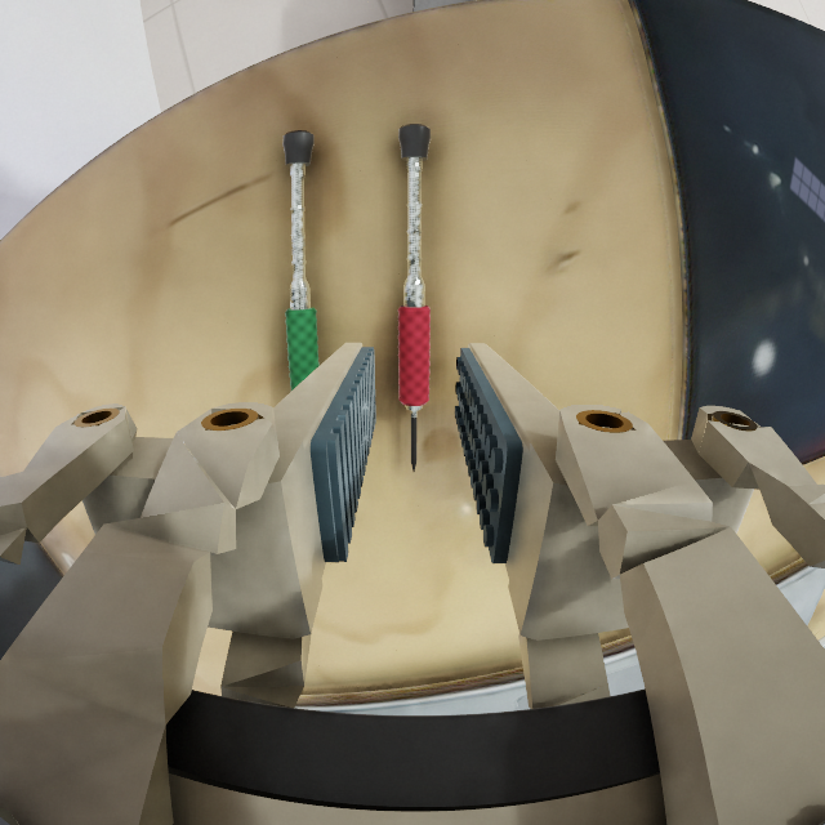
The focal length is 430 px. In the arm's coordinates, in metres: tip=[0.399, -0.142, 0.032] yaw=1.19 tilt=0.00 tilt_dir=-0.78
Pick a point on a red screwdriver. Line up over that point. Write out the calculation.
Red screwdriver: at (418, 369)
Spot straight below the gripper: (415, 361)
Gap right in the image ≈ 0.001 m
Gap up in the image ≈ -0.002 m
Image right, in the arm's axes = (cos(yaw), sin(yaw)) = (cos(1.19), sin(1.19)) = (0.372, 0.928)
Image up, in the arm's axes = (-sin(yaw), cos(yaw)) = (-0.928, 0.372)
Move = gap right × image right + gap up × image up = 0.001 × (0.372, 0.928) + (-0.002) × (-0.928, 0.372) = (0.002, 0.000) m
Target = tip + move = (0.399, -0.142) + (0.002, 0.000) = (0.401, -0.142) m
Distance to move = √(0.002² + 0.000²) = 0.002 m
Lined up before the move (within 0.02 m)? 0.002 < 0.02, so yes
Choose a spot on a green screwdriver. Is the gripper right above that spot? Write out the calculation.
Green screwdriver: at (298, 335)
Spot straight below the gripper: (415, 361)
Gap right in the image ≈ -0.035 m
Gap up in the image ≈ 0.009 m
Image right, in the arm's axes = (cos(yaw), sin(yaw)) = (cos(1.19), sin(1.19)) = (0.372, 0.928)
Image up, in the arm's axes = (-sin(yaw), cos(yaw)) = (-0.928, 0.372)
Move = gap right × image right + gap up × image up = -0.035 × (0.372, 0.928) + 0.009 × (-0.928, 0.372) = (-0.021, -0.029) m
Target = tip + move = (0.399, -0.142) + (-0.021, -0.029) = (0.378, -0.171) m
Distance to move = √((-0.021)² + (-0.029)²) = 0.036 m
Lined up (within 0.02 m)? 0.036 ≥ 0.02, so no
